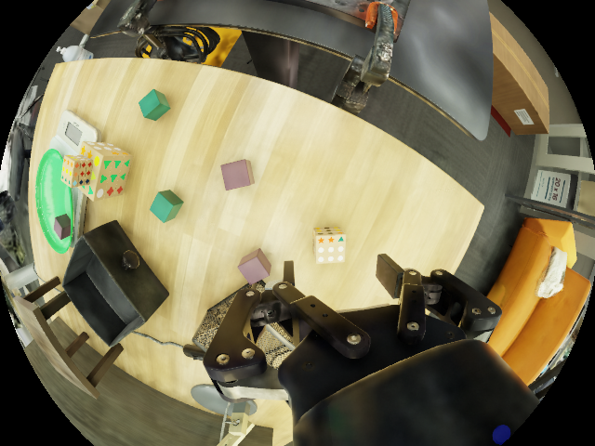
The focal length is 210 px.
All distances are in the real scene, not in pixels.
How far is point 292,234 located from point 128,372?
22.39 inches

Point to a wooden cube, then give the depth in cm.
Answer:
[107,176], 16.4 cm

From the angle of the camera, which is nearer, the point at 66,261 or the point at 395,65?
the point at 395,65

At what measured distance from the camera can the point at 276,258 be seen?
0.770 ft

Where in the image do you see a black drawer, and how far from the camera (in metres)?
[99,257], 0.160 metres

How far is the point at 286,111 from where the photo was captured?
0.196 metres

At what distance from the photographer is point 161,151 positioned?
0.200m

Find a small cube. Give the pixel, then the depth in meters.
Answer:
(330, 252), 0.202 meters

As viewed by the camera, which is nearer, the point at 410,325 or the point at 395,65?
the point at 410,325

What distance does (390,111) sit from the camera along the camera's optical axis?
84.6cm

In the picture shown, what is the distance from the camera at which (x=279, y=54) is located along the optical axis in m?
0.251

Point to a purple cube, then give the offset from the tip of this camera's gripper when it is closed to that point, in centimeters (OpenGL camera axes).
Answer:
(253, 263), offset (-7.7, -0.7, -3.8)

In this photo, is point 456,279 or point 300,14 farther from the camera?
point 300,14

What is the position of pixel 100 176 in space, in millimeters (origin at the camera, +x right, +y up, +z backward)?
(-218, 52, -153)

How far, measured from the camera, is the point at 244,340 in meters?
0.072

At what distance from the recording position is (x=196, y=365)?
0.929 ft

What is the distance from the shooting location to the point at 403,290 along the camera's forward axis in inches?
3.68

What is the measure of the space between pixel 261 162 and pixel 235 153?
3.0 centimetres

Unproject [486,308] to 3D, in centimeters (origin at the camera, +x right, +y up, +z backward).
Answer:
(9.5, -4.3, -6.7)

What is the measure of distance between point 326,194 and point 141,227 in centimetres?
23.9

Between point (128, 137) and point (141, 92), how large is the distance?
63 mm
